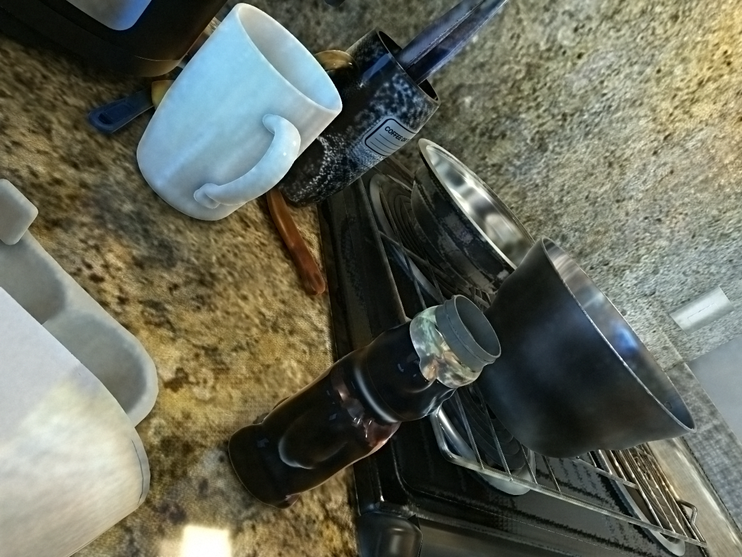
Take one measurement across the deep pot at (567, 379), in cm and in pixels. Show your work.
Real size ≈ 15.6 cm
Edge pixels: (498, 290), (625, 449)
Size in the image = √((625 − 498)² + (449 − 290)²) = 203 px
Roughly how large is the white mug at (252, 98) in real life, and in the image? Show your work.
Real size ≈ 14.5 cm
Edge pixels: (164, 200), (301, 43)
Size in the image = √((301 − 164)² + (200 − 43)²) = 208 px
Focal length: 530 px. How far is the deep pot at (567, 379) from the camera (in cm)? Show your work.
Depth = focal length × real size ÷ size in the image = 530 × 15.6 ÷ 203 = 40.7 cm
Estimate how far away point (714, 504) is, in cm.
115.4
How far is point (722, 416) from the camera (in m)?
1.294
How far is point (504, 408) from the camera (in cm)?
42.8
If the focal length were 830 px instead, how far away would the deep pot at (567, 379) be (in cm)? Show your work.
Depth = focal length × real size ÷ size in the image = 830 × 15.6 ÷ 203 = 63.8 cm
